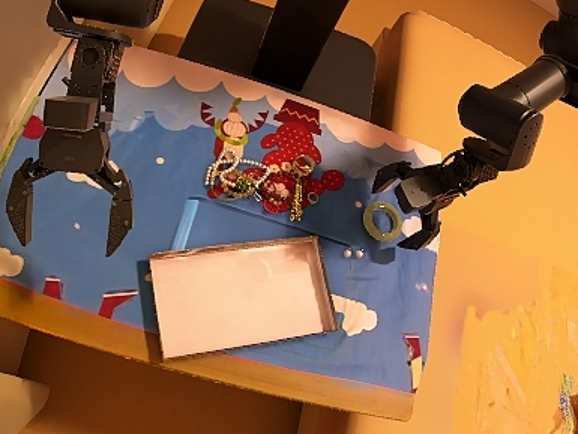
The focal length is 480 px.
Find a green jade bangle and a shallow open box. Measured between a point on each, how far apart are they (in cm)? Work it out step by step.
Green jade bangle: at (376, 235), depth ~ 90.8 cm
Shallow open box: at (233, 292), depth ~ 80.3 cm
Gap in the image plane ~ 27.8 cm
Depth gap = 90.8 - 80.3 = 10.5 cm
Straight-line distance = sqrt(gap in the image plane**2 + depth gap**2) = sqrt(27.8**2 + 10.5**2) = 29.7 cm
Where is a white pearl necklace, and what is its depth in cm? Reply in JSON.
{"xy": [239, 185], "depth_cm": 83.5}
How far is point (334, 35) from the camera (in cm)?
137.9
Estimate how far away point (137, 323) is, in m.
0.739
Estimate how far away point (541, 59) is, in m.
0.706
